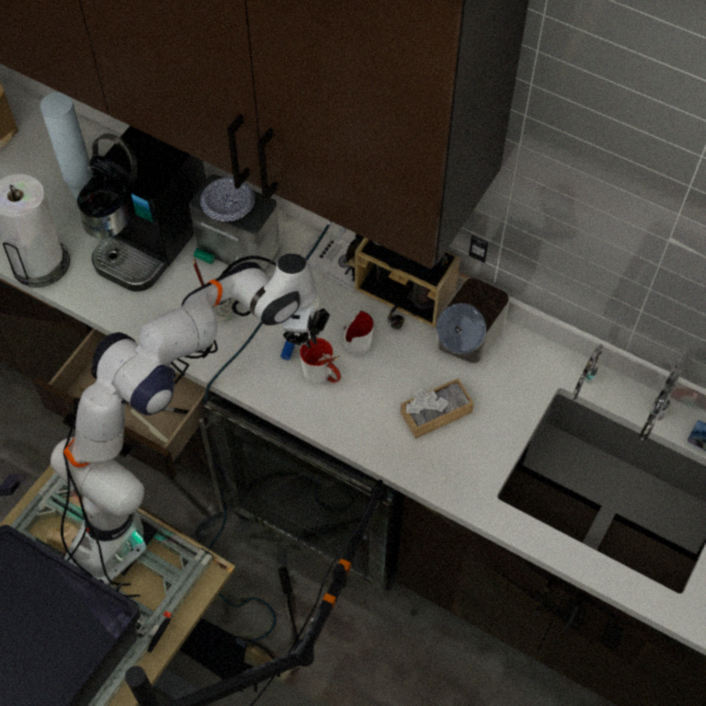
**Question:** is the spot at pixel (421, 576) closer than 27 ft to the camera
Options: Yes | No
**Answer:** Yes

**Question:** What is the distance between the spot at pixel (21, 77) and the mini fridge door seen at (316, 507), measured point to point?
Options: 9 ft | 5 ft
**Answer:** 5 ft

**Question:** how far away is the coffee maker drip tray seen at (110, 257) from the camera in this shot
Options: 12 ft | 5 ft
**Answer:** 12 ft

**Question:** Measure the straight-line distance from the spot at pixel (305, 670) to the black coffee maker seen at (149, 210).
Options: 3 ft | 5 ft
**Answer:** 5 ft

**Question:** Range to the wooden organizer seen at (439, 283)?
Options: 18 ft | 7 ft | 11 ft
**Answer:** 11 ft

